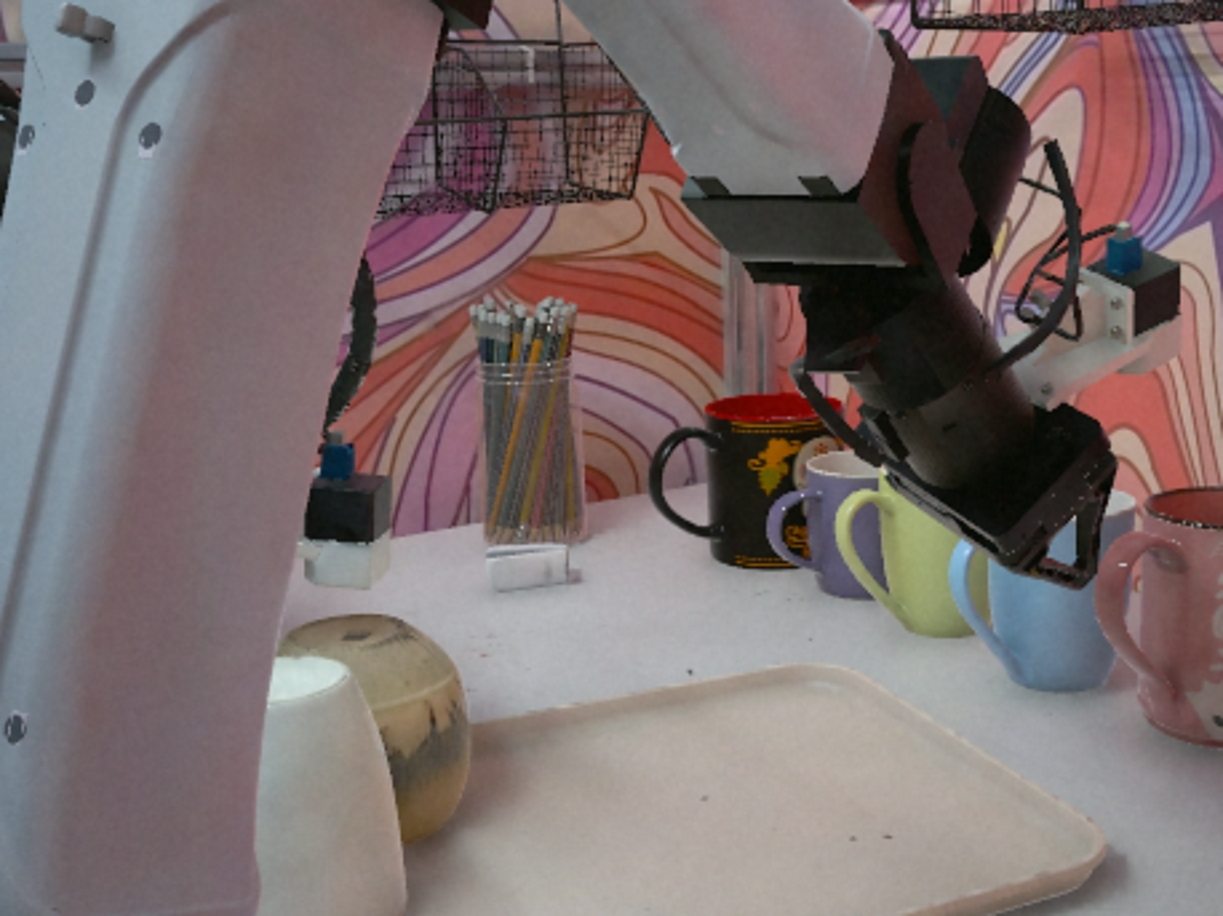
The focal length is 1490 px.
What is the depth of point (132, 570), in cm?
25.4
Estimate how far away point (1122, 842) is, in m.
0.659
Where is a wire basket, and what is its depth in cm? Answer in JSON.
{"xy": [615, 196], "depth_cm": 118.3}
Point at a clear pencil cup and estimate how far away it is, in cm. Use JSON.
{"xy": [540, 444], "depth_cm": 112.4}
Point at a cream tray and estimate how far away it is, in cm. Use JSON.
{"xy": [789, 773], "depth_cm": 72.9}
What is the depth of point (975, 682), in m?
0.853
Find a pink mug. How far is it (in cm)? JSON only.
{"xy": [1192, 551], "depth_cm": 73.0}
